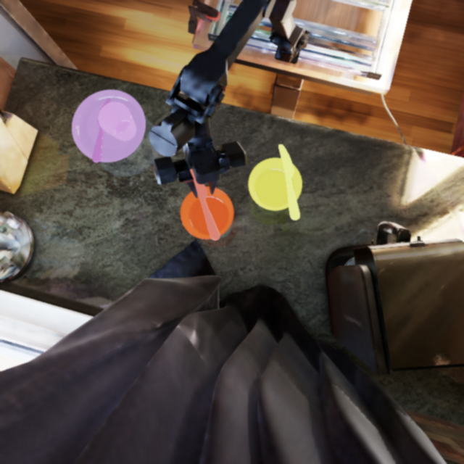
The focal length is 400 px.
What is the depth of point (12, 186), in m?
1.02
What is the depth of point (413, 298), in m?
0.64
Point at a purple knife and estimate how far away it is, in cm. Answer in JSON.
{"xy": [96, 158], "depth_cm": 97.2}
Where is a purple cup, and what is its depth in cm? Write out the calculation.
Location: (119, 129)
Edges: (100, 109), (136, 131)
Span in pixels = sqrt((136 - 100)**2 + (131 - 109)**2) = 42 px
Physical span ~ 9.5 cm
Distance = focal length * physical span / span in pixels = 400 * 9.5 / 42 = 90.5 cm
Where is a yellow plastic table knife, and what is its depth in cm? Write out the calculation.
Location: (291, 191)
Edges: (284, 147), (296, 220)
Span in pixels = sqrt((296 - 284)**2 + (220 - 147)**2) = 74 px
Physical span ~ 16.7 cm
Distance = focal length * physical span / span in pixels = 400 * 16.7 / 74 = 90.3 cm
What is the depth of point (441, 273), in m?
0.64
